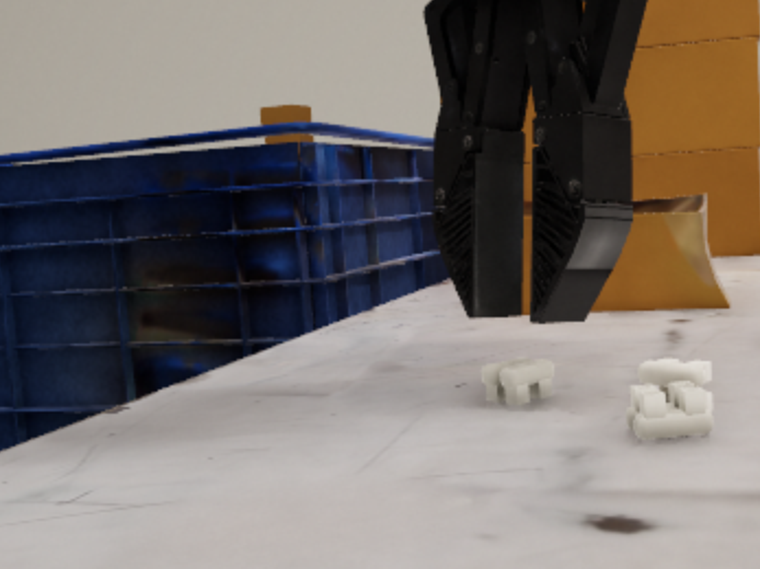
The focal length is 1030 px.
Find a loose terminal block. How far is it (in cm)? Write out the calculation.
Position in the image: (647, 414)
Edges: (626, 414), (704, 406)
Size in pixels = √((704 - 626)² + (414 - 406)²) = 78 px
Actual size ≈ 2.5 cm
Depth = focal length · actual size / size in pixels = 1030 · 2.5 / 78 = 33.0 cm
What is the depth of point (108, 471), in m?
0.324
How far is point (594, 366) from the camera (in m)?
0.450
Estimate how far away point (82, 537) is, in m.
0.260
